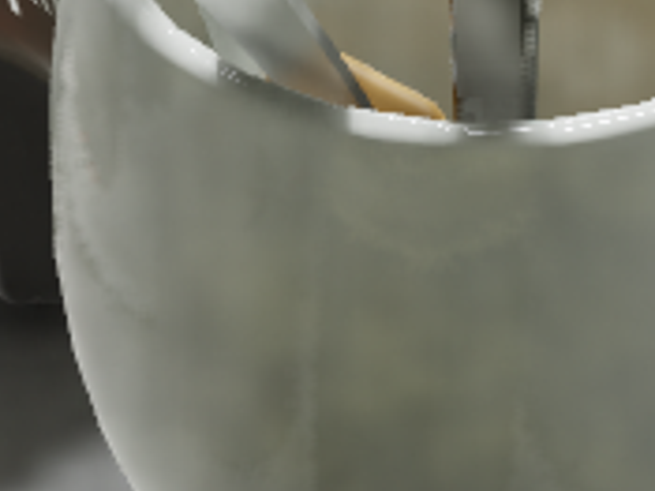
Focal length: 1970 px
* **the spot at pixel (226, 245) camera depth (inches):** 7.6
* **the spot at pixel (451, 376) camera depth (inches):** 7.6
* **lens-to-spot at pixel (634, 331) distance (inches):** 7.6
* **measured depth of the spot at pixel (233, 354) (inches):** 7.9
* **Euclidean the spot at pixel (436, 219)–the spot at pixel (634, 331) (inches):** 1.0
* **est. distance the spot at pixel (226, 245) to the spot at pixel (218, 429) (inches):** 1.0
* **lens-to-spot at pixel (218, 429) distance (inches):** 8.2
* **the spot at pixel (16, 5) distance to camera (inches):** 11.3
